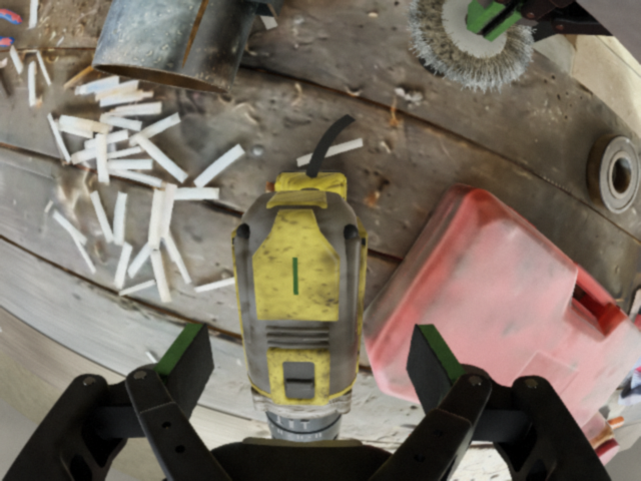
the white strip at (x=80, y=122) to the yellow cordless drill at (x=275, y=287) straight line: 37.8 centimetres
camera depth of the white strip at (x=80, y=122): 29.3 centimetres
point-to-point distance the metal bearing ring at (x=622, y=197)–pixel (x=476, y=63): 34.7 centimetres
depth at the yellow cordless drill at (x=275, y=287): 10.8 centimetres
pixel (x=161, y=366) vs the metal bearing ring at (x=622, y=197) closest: pixel (x=161, y=366)
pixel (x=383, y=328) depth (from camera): 29.6 centimetres
